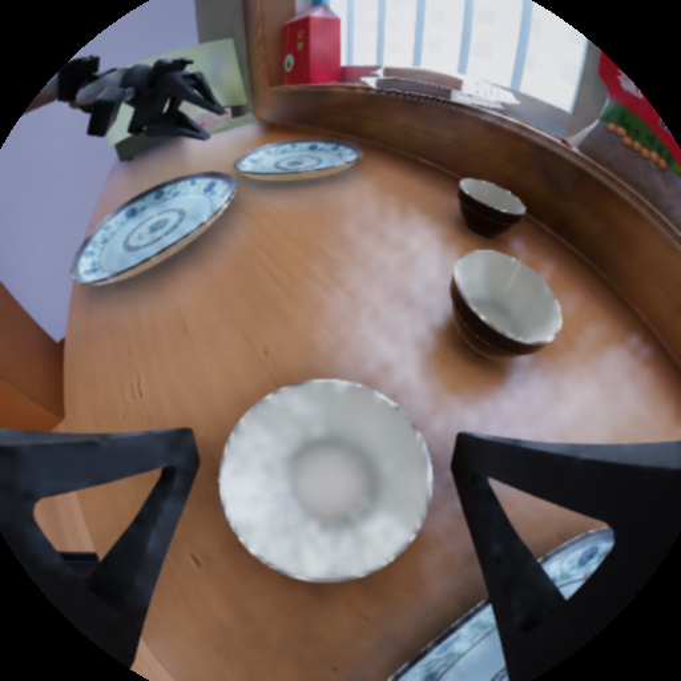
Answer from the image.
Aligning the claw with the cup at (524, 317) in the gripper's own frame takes 11 centimeters right and 4 centimeters up.
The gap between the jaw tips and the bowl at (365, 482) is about 3 centimeters.
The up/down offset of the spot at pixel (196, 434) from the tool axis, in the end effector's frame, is 1 centimeter down.
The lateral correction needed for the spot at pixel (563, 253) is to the right.
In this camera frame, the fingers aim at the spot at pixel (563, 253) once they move up.
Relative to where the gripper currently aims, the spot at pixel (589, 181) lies 24 centimeters right and 17 centimeters up.
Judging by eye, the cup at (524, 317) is 12 centimeters from the camera.
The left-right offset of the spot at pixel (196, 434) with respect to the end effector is 6 centimeters left.
